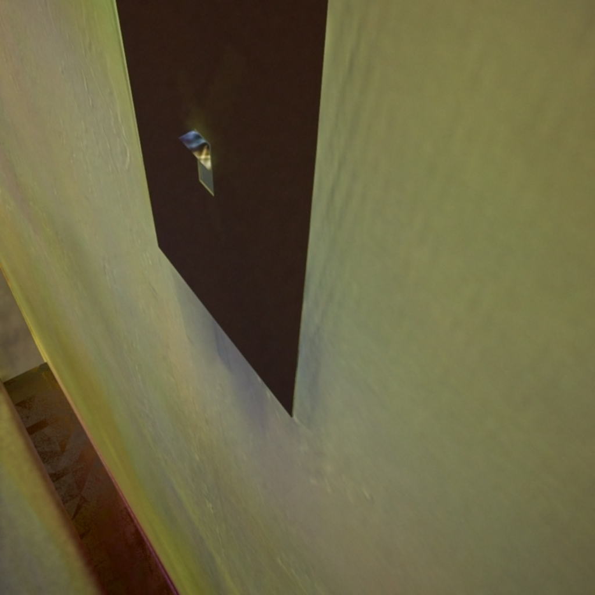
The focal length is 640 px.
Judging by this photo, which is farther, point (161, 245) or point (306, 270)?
point (161, 245)

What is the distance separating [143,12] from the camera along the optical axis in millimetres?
140

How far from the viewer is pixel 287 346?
0.157 meters

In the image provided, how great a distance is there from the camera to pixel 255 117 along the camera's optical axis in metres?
0.119

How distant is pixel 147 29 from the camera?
0.468ft

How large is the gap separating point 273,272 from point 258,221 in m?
0.013

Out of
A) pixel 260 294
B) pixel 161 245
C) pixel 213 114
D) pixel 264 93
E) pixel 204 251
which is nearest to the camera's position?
pixel 264 93

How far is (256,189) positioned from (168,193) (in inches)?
2.30

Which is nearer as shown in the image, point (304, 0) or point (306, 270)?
point (304, 0)

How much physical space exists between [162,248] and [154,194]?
2.5 cm

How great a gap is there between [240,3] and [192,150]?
4.3 cm

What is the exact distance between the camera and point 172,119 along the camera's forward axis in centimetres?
15.4

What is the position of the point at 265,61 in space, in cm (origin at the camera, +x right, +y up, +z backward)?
(-0.5, 4.0, -10.7)

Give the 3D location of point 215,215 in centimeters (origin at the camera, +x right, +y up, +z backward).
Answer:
(-2.0, 2.0, -15.9)

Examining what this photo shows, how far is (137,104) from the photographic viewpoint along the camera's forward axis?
0.560ft

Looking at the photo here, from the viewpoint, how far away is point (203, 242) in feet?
0.575

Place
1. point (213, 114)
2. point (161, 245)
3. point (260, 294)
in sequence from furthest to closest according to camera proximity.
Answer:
point (161, 245), point (260, 294), point (213, 114)

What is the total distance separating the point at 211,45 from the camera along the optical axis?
121mm

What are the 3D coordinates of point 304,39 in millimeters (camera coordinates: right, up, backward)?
(1, 38, -95)

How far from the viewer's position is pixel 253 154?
12.6 centimetres

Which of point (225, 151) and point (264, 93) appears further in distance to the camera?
point (225, 151)

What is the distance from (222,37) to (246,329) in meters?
0.084

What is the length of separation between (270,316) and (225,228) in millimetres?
25
